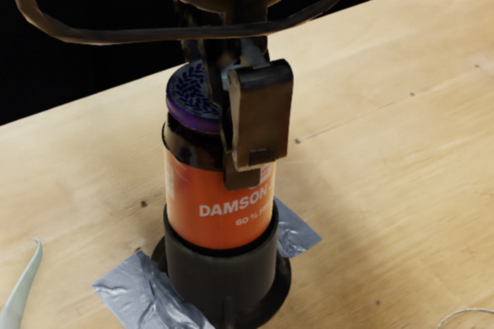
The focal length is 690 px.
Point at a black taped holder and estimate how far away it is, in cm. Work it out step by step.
Position in the image: (266, 279)
Endpoints: (158, 266), (290, 262)
Size in pixels = √((290 − 158)² + (266 − 262)²) = 132 px
Physical size ≈ 10.0 cm
Depth = focal length × physical size ÷ size in pixels = 690 × 10.0 ÷ 132 = 52.3 cm
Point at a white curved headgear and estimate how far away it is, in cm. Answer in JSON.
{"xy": [7, 320], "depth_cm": 45.9}
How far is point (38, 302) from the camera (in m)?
0.50
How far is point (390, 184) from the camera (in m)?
0.58
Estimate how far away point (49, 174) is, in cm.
59.3
